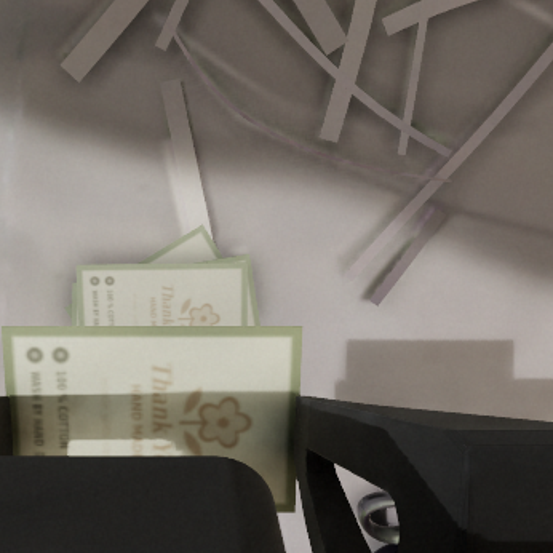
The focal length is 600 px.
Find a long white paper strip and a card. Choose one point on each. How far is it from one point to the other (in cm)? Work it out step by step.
Long white paper strip: pixel (194, 192), depth ≈ 22.9 cm
Card: pixel (254, 314), depth ≈ 23.3 cm
Gap across the image ≈ 5.2 cm
Depth gap = 23.3 - 22.9 = 0.4 cm
Distance = sqrt(gap across the image^2 + depth gap^2) = sqrt(5.2^2 + 0.4^2) = 5.2 cm
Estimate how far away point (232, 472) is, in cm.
5.3
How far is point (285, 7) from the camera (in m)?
0.22
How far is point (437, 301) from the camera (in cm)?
24.0
